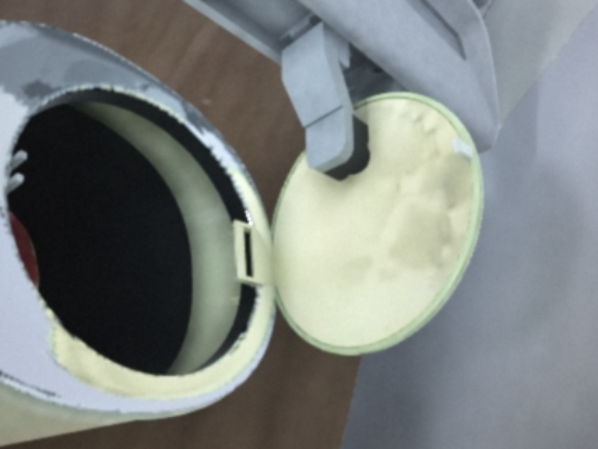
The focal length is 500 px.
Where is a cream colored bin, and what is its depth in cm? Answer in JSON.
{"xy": [180, 326], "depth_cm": 19.7}
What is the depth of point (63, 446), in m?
0.227
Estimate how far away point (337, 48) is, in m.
0.177
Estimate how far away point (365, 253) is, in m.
0.168
